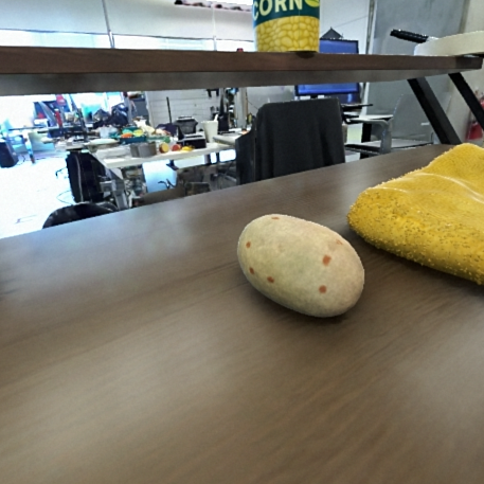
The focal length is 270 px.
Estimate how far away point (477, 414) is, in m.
0.077
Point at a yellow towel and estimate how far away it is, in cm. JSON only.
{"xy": [448, 210], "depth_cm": 14.5}
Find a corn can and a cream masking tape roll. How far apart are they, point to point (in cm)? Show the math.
Corn can: pixel (294, 20), depth ≈ 23.4 cm
Cream masking tape roll: pixel (468, 48), depth ≈ 34.6 cm
Difference in the image plane ≈ 25.0 cm
Depth difference = 34.6 − 23.4 = 11.2 cm
Distance = √(difference in the image plane² + depth difference²) = √(25.0² + 11.2²) = 27.4 cm
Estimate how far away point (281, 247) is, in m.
0.109
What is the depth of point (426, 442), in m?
0.072
